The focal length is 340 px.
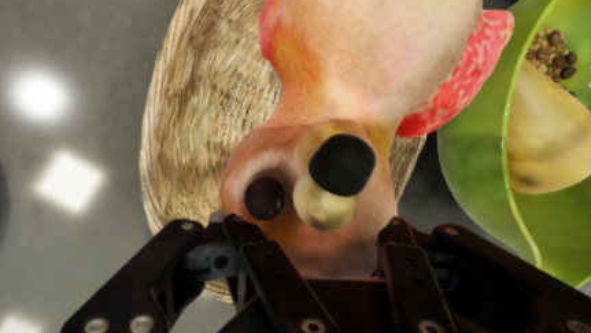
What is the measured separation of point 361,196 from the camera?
0.12 metres

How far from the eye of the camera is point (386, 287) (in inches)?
3.93

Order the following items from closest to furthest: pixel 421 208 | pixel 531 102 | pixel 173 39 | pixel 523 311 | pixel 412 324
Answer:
1. pixel 412 324
2. pixel 523 311
3. pixel 173 39
4. pixel 531 102
5. pixel 421 208

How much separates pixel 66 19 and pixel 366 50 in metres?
0.18

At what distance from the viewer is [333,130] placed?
4.10 inches

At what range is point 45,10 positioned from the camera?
0.616ft

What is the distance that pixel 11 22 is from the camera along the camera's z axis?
7.14 inches

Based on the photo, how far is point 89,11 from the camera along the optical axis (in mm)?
197

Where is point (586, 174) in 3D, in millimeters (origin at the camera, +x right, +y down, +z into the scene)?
(186, 7, 260)

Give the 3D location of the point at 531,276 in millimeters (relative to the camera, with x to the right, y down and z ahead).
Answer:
(66, 32, 109)

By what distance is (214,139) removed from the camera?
0.23 metres

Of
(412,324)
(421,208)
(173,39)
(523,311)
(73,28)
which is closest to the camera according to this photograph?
(412,324)

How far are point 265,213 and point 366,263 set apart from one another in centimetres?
4.2

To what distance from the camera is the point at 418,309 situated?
8.3 cm

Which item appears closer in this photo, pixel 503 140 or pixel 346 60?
pixel 346 60

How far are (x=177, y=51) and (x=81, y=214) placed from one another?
124 mm

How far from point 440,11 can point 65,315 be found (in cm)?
26.2

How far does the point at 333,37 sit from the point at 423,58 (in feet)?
0.10

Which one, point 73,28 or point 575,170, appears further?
point 575,170

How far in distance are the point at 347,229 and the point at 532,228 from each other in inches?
9.54

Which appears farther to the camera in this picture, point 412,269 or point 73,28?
point 73,28

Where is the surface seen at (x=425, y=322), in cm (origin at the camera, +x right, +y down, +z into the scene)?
(2.8, 3.4, 7.9)

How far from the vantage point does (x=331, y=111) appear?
0.13 meters
